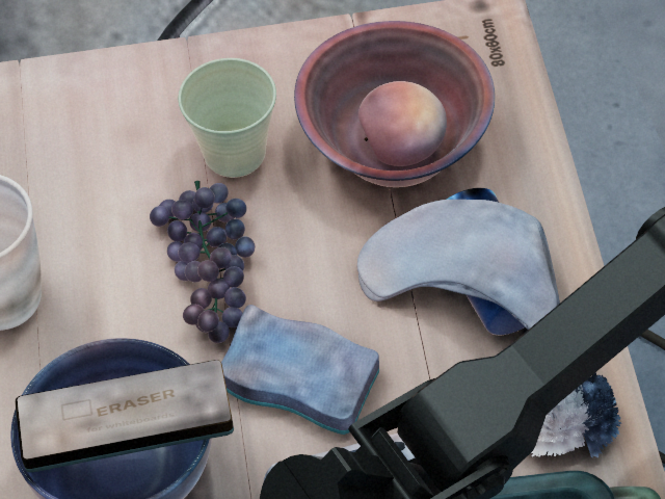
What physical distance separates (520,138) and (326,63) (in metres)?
0.174

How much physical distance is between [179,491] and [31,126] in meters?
0.416

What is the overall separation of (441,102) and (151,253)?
279 mm

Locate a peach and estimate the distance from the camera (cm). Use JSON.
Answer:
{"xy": [393, 135], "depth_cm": 142.1}

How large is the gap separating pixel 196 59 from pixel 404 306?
317 millimetres

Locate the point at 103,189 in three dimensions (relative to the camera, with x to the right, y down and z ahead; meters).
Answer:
(-0.191, -0.050, 1.477)

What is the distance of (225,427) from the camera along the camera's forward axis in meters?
1.245

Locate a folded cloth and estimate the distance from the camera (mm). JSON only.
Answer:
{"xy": [435, 250], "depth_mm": 1369}

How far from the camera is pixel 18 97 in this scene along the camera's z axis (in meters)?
1.539

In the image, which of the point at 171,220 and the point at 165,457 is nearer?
the point at 165,457

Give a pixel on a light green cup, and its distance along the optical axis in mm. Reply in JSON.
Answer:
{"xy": [216, 95], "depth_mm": 1473}

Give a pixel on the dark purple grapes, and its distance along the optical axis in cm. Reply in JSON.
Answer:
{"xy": [191, 317], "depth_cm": 136.5}

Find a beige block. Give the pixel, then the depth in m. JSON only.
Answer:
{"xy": [88, 426], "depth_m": 1.241}

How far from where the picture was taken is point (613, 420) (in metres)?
1.305

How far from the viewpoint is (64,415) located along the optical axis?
1.247 metres

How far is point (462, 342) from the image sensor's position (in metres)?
1.378

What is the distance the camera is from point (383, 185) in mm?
1450

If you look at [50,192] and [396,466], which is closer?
[396,466]

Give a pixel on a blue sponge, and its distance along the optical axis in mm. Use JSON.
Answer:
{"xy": [291, 370], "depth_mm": 1340}

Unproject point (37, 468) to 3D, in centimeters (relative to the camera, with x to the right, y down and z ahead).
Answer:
(-20.6, 15.3, 123.9)

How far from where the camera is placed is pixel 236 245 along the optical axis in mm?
1413

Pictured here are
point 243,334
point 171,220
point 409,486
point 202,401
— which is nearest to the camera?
point 409,486

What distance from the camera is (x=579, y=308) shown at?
1107 millimetres
